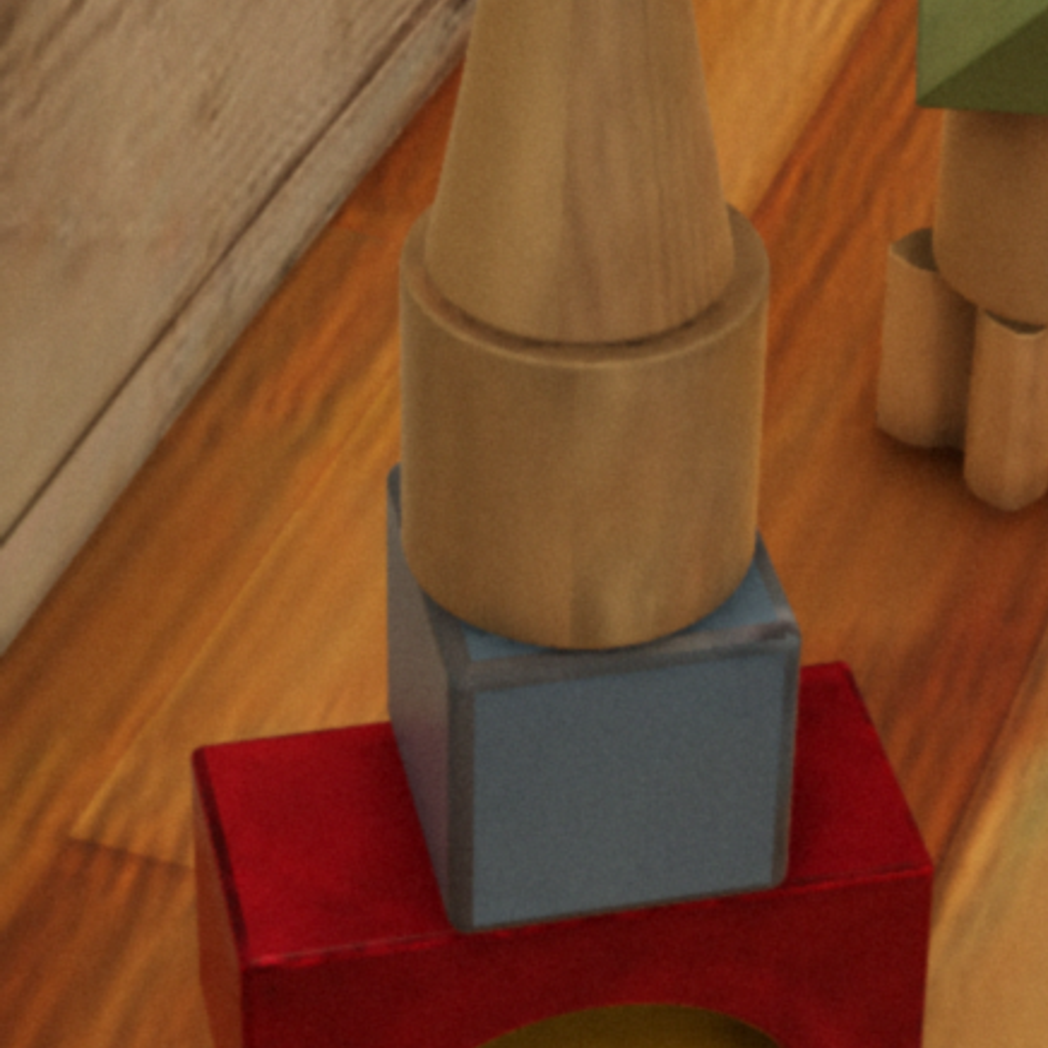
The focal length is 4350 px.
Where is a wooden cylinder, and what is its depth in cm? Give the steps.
Pixel: (503, 431)
Edge pixels: (402, 425), (761, 425)
Size in the image = 761 - 402 = 359 px
True size ≈ 2.9 cm
Distance = focal length · true size / size in the image = 4350 · 2.9 / 359 = 35.1 cm
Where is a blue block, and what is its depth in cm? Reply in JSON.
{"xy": [544, 736], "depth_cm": 35.3}
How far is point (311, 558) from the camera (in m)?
0.50
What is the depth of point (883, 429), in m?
0.52
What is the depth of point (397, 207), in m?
0.56
